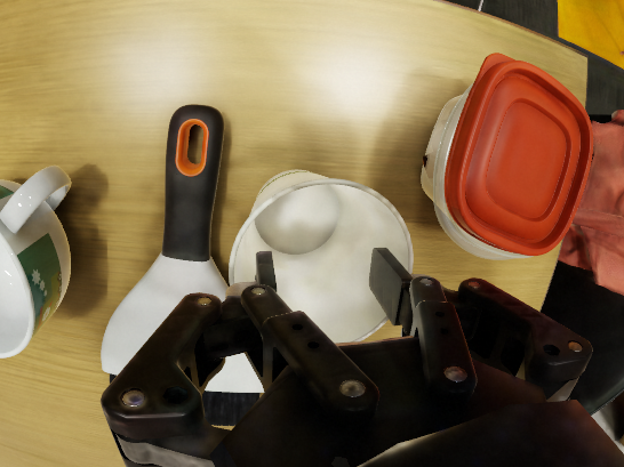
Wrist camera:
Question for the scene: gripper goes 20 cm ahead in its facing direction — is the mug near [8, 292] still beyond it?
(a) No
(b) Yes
a
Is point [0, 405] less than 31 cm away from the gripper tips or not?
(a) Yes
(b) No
b
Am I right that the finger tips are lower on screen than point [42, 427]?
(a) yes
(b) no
b
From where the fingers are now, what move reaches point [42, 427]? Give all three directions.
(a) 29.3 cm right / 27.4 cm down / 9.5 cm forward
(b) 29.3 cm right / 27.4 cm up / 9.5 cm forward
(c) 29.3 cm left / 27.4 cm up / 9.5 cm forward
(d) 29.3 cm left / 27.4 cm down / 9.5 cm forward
d
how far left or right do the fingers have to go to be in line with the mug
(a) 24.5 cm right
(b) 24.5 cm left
b
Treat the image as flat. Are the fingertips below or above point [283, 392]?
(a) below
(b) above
b
